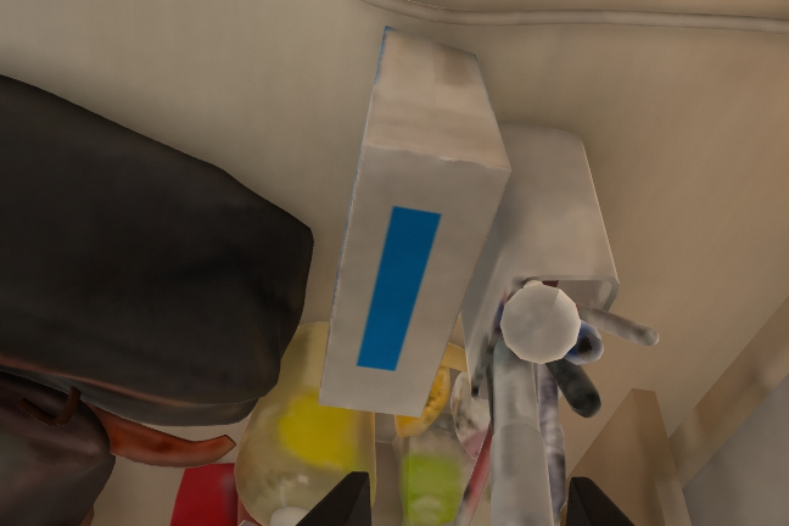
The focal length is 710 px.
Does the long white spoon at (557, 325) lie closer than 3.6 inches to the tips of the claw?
Yes.
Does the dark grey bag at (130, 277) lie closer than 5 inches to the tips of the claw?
No.
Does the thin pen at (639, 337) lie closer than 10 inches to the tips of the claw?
Yes.
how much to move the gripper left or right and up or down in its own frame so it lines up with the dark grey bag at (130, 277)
Left 5.5 inches, down 1.6 inches.
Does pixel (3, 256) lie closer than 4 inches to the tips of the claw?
No.
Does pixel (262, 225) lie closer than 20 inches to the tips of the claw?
Yes.
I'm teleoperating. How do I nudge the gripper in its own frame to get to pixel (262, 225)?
Left 4.2 inches, down 1.8 inches, forward 9.6 inches.
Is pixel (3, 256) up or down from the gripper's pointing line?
Down.
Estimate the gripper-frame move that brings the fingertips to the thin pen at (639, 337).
Right 2.3 inches, down 1.6 inches, forward 5.0 inches.
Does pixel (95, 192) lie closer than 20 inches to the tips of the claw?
Yes.
